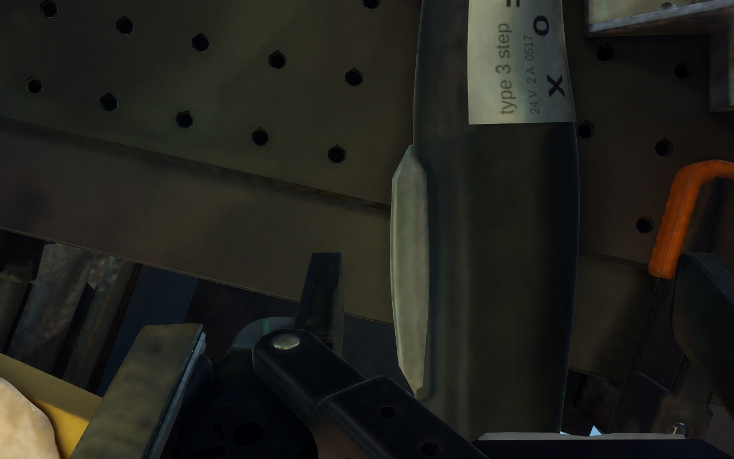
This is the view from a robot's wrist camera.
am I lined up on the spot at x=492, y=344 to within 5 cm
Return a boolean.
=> true
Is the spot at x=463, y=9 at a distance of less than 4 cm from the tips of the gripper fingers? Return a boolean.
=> false
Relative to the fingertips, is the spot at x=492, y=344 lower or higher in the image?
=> lower
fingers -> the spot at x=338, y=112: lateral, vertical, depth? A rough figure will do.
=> left 5 cm / up 3 cm / forward 6 cm
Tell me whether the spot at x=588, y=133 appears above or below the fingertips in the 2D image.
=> above
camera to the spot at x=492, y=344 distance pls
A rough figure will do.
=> approx. 19 cm
